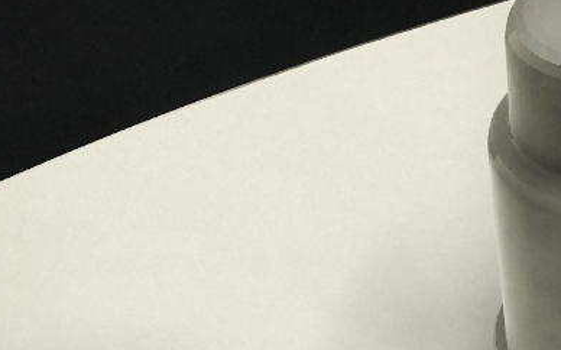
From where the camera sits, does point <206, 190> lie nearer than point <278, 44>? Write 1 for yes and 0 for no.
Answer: 1
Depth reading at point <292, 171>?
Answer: 481 mm
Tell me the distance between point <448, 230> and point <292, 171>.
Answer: 32 mm
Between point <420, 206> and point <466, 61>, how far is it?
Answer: 37 mm
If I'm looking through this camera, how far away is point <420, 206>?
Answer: 469 mm
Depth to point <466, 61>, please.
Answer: 496 mm
